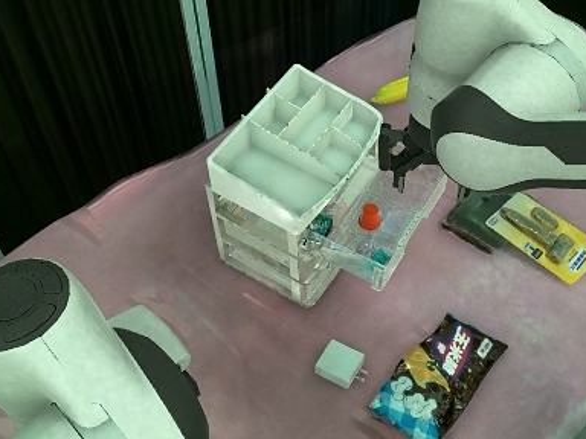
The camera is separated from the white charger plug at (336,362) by 1.142 meters.
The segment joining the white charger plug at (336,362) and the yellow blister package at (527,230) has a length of 0.360 meters.
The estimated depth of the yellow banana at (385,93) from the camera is 1.428 meters.
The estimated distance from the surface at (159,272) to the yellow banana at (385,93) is 0.494 meters.
